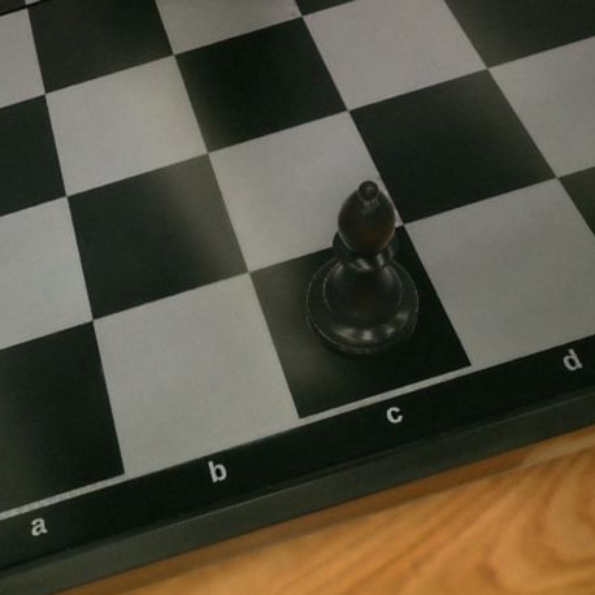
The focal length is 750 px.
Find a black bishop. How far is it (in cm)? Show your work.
Location: (360, 305)
Edge pixels: (332, 259), (416, 293)
Span in the image = sqrt((416 - 332)^2 + (293 - 259)^2) = 91 px
True span: about 1.6 cm
Depth = focal length * true span / span in the image = 750 * 1.6 / 91 = 13.2 cm
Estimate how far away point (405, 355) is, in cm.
13.3
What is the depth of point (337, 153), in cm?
15.6
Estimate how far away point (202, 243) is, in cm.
15.0
